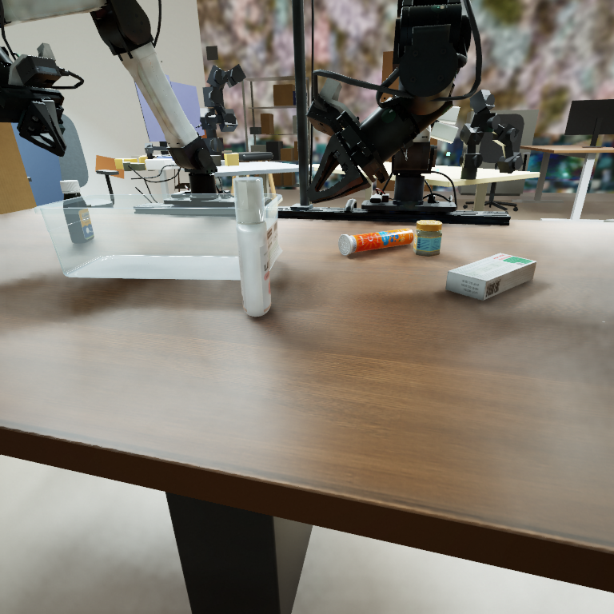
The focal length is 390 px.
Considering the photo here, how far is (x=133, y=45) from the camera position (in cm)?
75.7

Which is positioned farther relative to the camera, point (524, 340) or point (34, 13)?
point (34, 13)

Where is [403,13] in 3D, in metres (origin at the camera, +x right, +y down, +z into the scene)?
(0.110, -0.336, 0.452)

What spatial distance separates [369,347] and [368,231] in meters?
0.48

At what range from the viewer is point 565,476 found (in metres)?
0.22

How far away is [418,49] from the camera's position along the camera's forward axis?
391mm

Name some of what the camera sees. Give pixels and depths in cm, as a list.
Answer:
- clear plastic container (113, 223): 51.3 cm
- orange tube (372, 241): 64.4 cm
- small jar (424, 244): 62.2 cm
- white bottle (257, 289): 41.3 cm
- white box (493, 277): 45.8 cm

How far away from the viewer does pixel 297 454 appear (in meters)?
0.24

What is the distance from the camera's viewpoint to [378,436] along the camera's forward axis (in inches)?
10.10

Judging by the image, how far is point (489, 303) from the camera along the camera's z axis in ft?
1.49

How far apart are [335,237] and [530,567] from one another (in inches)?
24.30

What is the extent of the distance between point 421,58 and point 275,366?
0.33 m

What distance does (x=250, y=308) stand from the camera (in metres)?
0.42

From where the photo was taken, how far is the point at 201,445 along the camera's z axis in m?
0.25

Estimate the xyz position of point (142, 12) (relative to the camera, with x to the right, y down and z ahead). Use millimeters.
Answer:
(-309, -555, 742)

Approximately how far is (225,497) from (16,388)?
20.4 cm

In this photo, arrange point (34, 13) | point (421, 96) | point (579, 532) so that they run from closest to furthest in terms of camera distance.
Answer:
point (579, 532) < point (421, 96) < point (34, 13)

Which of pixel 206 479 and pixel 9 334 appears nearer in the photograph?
pixel 206 479
